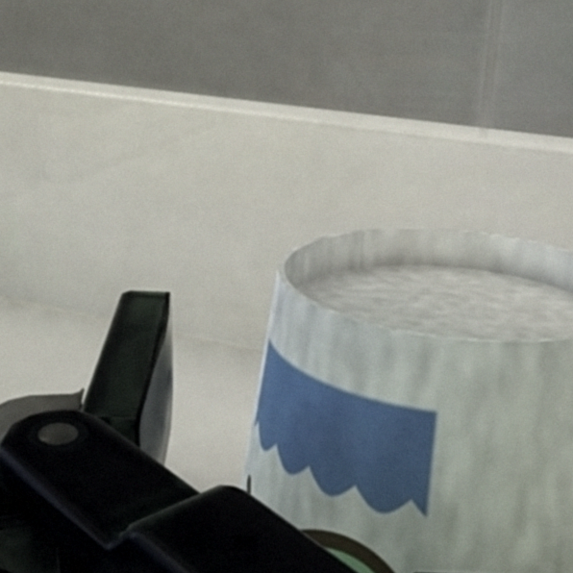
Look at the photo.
Would the spot at [555, 533] be more than 37 centimetres from the camera in this shot? True or false?
Answer: False
Depth of the spot at [87, 127] from the viewer? Reply in plain English.
Answer: In this image, the depth of the spot at [87, 127] is roughly 47.3 centimetres.
Is the spot at [447, 101] or is the spot at [70, 71] the farther one from the camera? Reply in plain English.
Answer: Comparing the spot at [447, 101] with the spot at [70, 71], the object at greater depth is the spot at [70, 71].
From where this photo was taken, how far away is the spot at [311, 200]? Reply in plain English.
Answer: The spot at [311, 200] appears at a camera distance of 44.0 centimetres.
